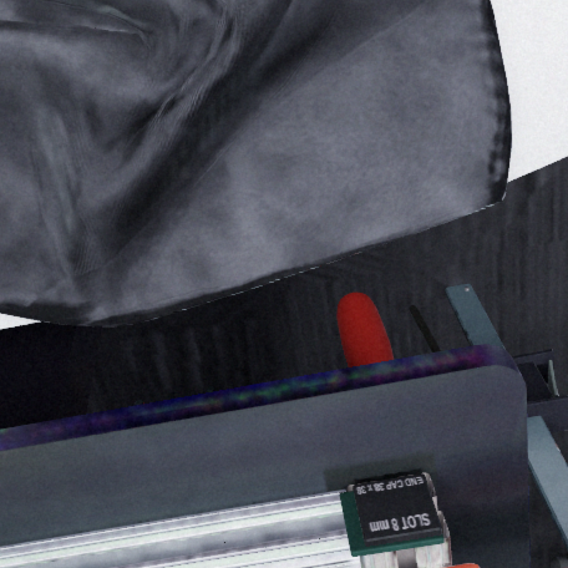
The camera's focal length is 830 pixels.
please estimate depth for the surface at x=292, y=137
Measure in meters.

About 0.387 m

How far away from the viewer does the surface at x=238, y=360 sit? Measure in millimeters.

About 1381 mm

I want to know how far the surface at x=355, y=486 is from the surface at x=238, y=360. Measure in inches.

About 39.9 in

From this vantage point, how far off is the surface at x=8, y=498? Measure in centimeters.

About 37.0 cm

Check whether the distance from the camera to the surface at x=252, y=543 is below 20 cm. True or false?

False

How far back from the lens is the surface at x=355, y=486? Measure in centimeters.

About 37.4 cm

